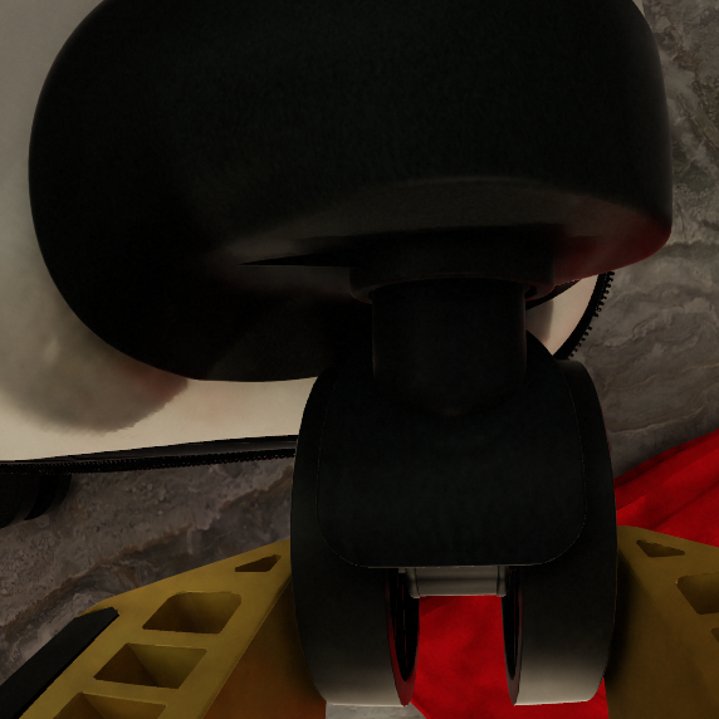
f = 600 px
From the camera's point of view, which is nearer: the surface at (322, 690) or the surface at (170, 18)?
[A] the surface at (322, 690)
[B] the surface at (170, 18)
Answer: B
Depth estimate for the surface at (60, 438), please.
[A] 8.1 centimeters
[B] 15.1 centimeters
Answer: A
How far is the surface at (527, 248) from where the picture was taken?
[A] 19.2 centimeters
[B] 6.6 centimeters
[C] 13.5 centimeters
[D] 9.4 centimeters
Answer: B
